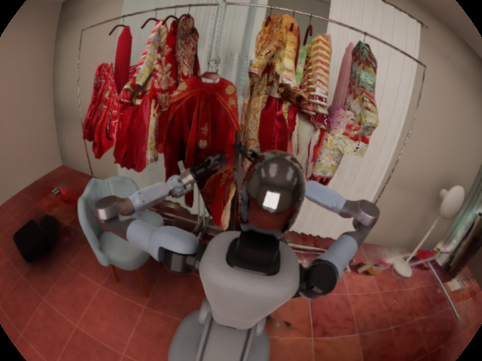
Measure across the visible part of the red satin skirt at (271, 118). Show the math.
Physical span ≈ 14.1 cm
Opposite edges: (259, 120), (283, 118)
Apparent span = sqrt((283 - 259)^2 + (120 - 118)^2) = 24 px
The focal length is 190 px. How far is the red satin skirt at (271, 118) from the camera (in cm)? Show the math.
Distance = focal length * physical span / apparent span = 190 * 14.1 / 24 = 111.6 cm
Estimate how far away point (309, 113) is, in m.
0.990
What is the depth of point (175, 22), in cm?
88.7
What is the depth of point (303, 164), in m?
1.139
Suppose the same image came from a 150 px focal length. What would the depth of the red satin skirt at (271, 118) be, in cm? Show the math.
Distance = focal length * physical span / apparent span = 150 * 14.1 / 24 = 88.1 cm
